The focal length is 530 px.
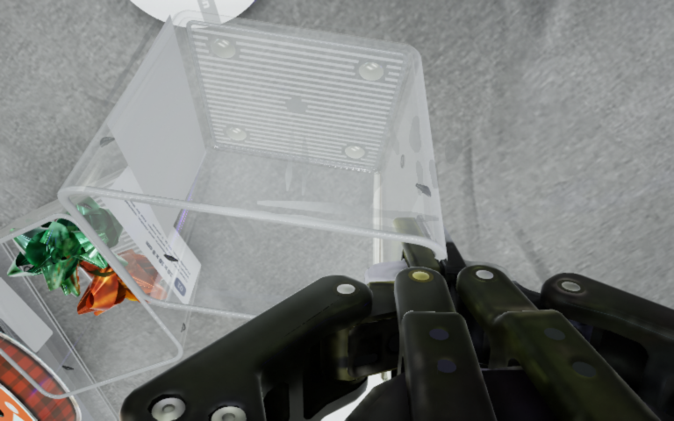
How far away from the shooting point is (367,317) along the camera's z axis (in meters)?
0.12

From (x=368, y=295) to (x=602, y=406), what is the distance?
2.00 inches

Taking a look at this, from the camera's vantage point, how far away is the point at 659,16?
253mm

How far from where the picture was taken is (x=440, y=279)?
12.3cm

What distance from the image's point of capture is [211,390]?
8.6 cm

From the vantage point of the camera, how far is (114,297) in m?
0.30

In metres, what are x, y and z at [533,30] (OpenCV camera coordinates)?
(0.096, -0.088, 0.260)

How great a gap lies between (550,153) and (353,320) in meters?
0.22

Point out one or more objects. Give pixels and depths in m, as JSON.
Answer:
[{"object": "clear bin", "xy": [284, 198], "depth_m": 0.132}]

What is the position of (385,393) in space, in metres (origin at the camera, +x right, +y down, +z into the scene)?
(0.008, 0.031, 0.090)

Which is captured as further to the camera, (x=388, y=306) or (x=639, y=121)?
(x=639, y=121)

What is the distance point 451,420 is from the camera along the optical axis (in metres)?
0.07

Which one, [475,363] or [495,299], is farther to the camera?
[495,299]

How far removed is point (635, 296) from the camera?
116mm

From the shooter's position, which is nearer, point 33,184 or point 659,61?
point 659,61

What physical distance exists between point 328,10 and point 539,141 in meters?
0.13

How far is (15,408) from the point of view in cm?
33.4

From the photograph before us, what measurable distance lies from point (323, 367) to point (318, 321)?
0.02 metres
